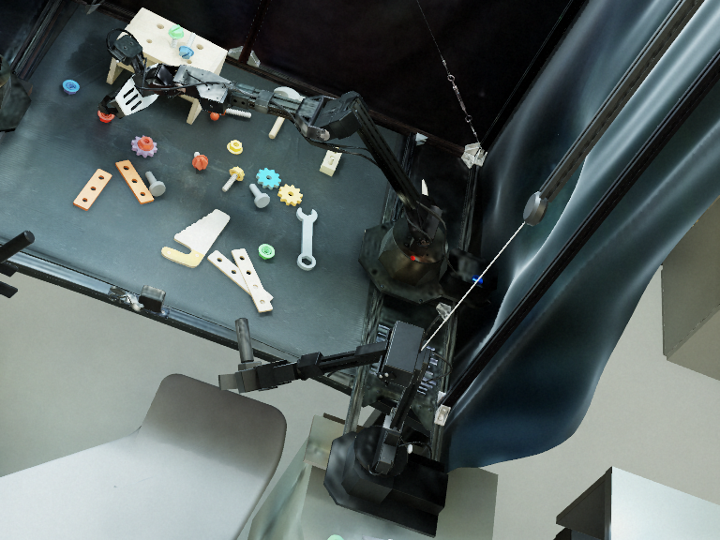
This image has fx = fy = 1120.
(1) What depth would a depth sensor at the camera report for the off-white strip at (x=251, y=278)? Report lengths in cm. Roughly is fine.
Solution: Its depth is about 222 cm.
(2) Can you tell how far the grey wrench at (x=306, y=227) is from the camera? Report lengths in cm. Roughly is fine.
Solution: Roughly 236 cm from the viewpoint.
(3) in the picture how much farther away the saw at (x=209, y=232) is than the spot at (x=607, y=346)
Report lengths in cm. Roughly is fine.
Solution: Depth difference is 54 cm.
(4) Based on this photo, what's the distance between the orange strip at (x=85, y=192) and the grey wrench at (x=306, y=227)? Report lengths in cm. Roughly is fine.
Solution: Close to 46 cm.
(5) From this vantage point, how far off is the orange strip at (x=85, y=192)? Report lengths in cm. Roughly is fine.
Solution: Its depth is about 221 cm.
